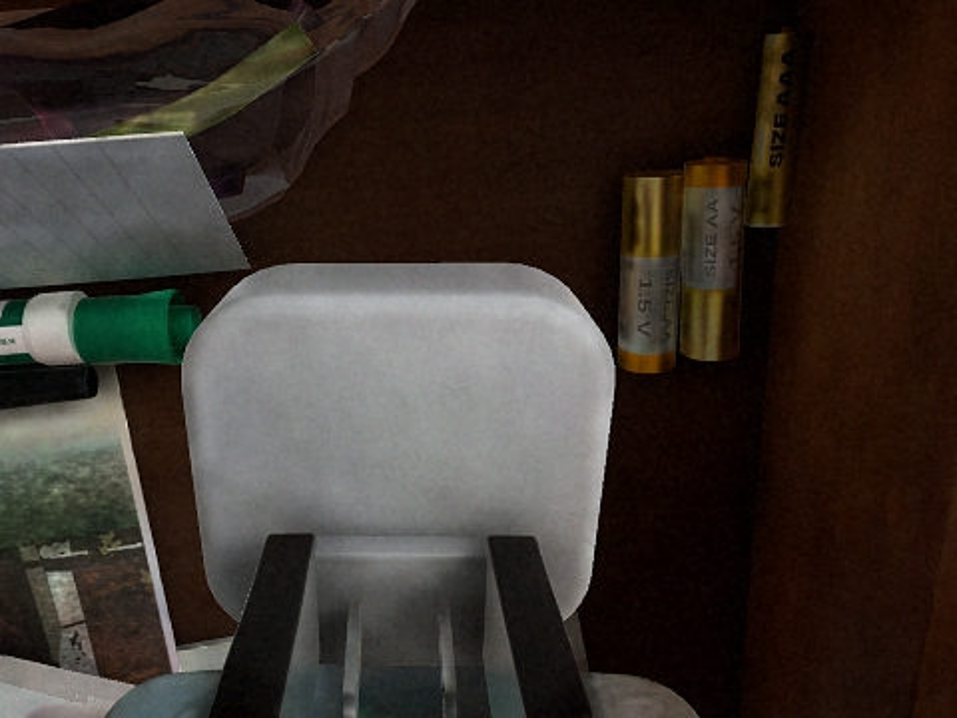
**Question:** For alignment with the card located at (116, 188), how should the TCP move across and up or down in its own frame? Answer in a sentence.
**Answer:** Jog 5.3 cm to the left and 5.3 cm up.

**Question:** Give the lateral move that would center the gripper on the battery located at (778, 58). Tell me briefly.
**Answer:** For the battery located at (778, 58): 8.4 cm to the right.

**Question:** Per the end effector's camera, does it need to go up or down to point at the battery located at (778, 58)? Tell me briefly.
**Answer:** Looks like up.

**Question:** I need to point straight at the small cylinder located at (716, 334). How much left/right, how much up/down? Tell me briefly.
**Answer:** About 7.7 cm to the right and 1.4 cm up.

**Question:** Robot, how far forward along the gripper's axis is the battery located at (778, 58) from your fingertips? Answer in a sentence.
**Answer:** It's 8.7 cm.

